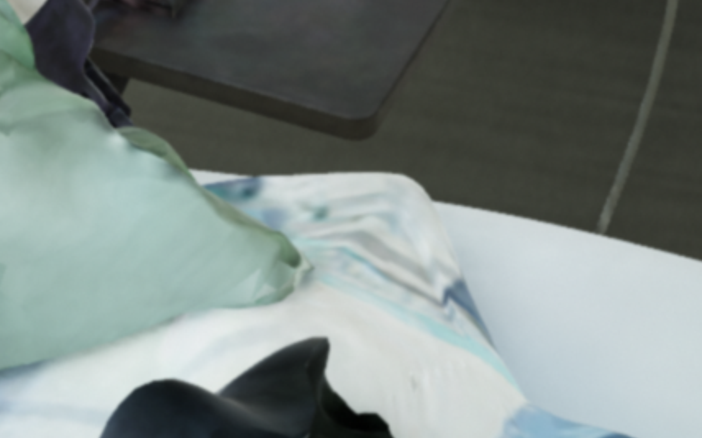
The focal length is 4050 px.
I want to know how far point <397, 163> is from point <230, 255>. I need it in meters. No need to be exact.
1.7 metres
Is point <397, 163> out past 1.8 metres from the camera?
Yes
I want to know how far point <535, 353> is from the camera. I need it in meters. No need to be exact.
1.8 metres
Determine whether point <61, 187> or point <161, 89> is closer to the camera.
Point <61, 187>
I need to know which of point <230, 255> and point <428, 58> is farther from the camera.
Point <428, 58>
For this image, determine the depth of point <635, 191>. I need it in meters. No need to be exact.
3.5 metres
